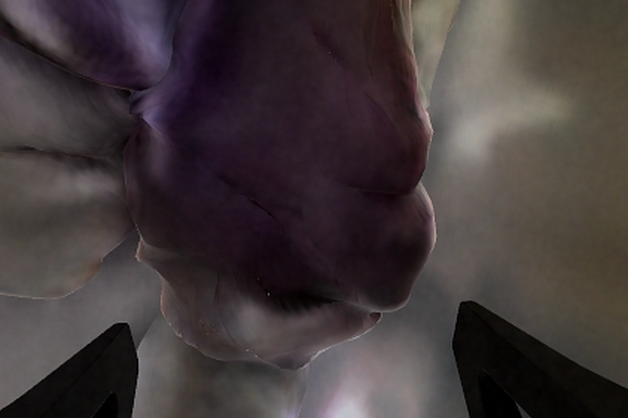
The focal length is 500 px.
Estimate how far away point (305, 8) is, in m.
0.086
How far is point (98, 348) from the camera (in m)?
0.095
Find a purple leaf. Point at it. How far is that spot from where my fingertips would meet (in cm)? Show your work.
Where the fingertips would meet: pixel (294, 333), depth ≈ 11.3 cm
Purple leaf: pixel (296, 207), depth ≈ 10.2 cm
Forward = object depth - fingertip depth = 10.2 - 11.3 = -1.1 cm
Right of the fingertips ≈ 0.1 cm
Down from the fingertips ≈ -2.8 cm
Distance = sqrt(forward^2 + right^2 + down^2) = sqrt((-1.1)^2 + 0.1^2 + (-2.8)^2) = 3.0 cm
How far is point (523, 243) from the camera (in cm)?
11.9
